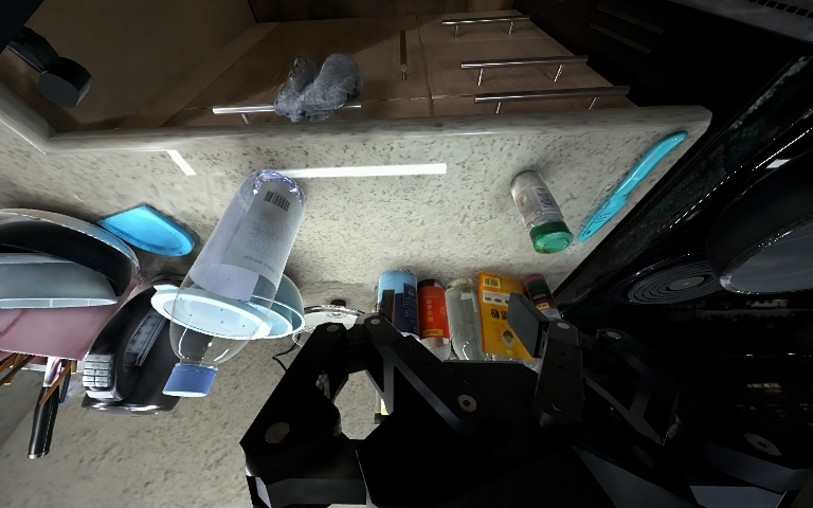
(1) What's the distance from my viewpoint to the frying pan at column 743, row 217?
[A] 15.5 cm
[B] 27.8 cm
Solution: B
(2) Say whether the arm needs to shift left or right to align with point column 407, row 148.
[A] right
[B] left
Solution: B
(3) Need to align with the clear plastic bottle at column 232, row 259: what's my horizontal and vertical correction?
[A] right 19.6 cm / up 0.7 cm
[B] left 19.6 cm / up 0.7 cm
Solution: B
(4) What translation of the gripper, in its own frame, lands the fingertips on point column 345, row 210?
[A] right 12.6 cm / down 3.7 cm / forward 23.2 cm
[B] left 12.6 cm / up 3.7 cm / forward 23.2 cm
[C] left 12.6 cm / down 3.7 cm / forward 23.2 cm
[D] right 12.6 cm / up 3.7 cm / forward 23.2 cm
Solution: B
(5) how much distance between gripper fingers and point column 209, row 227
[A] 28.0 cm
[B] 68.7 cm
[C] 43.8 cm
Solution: C
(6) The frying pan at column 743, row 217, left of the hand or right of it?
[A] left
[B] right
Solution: B
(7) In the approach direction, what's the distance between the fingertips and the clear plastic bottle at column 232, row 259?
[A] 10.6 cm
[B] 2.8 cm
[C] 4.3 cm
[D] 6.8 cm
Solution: D
